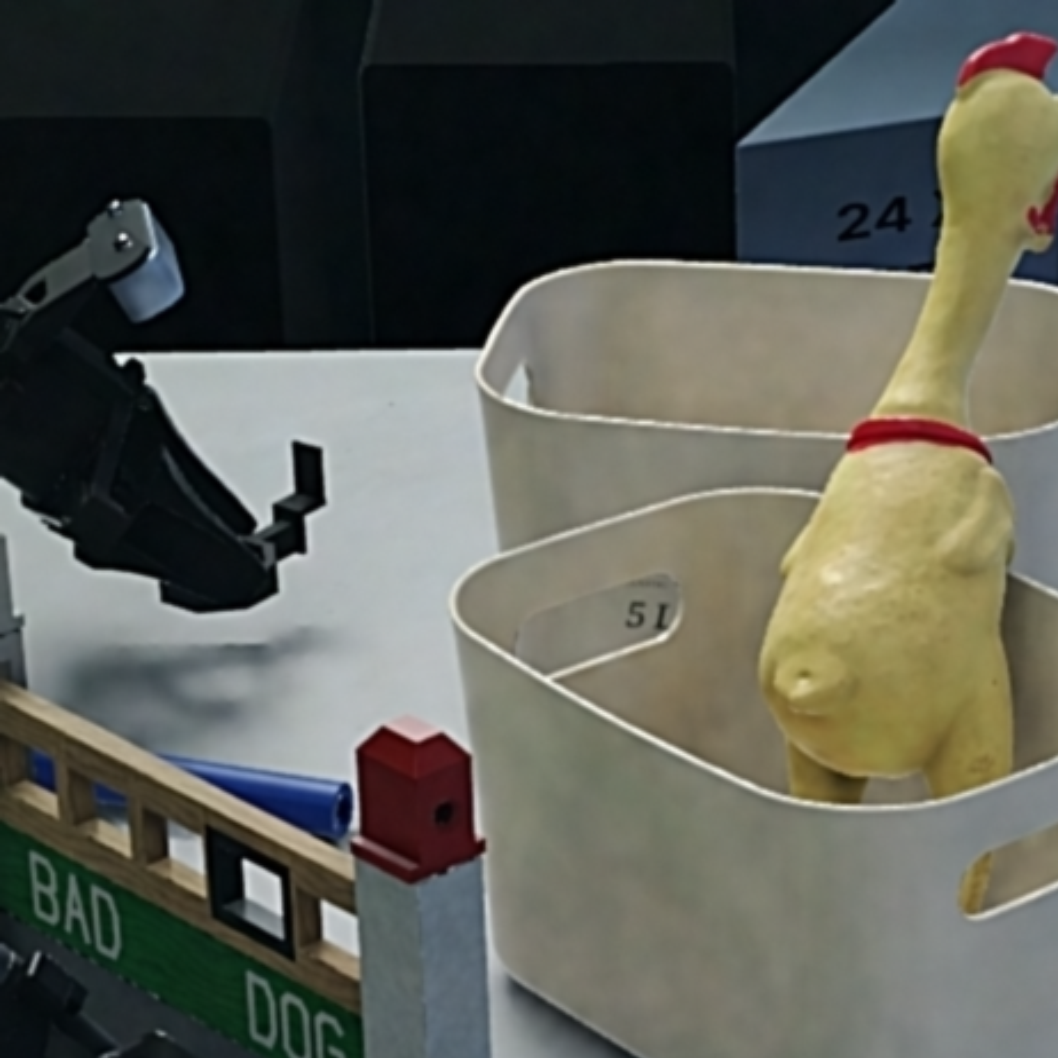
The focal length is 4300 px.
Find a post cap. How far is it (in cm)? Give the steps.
Location: (420, 814)
Edge pixels: (417, 719), (417, 881)
Size in pixels = 881 - 719 = 162 px
Actual size ≈ 4.8 cm
Depth = focal length * actual size / size in pixels = 4300 * 4.8 / 162 = 127.4 cm
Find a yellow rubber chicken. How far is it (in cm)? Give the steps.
Location: (898, 532)
Edge pixels: (878, 776), (958, 82)
Size in pixels = sqrt((958 - 878)^2 + (776 - 82)^2) = 699 px
Actual size ≈ 26.0 cm
Depth = focal length * actual size / size in pixels = 4300 * 26.0 / 699 = 159.9 cm
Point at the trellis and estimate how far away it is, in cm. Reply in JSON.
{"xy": [303, 942], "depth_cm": 134.1}
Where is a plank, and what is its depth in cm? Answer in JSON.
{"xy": [186, 967], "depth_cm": 139.2}
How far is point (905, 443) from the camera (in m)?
1.521
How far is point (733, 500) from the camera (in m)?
1.595
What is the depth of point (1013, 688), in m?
1.542
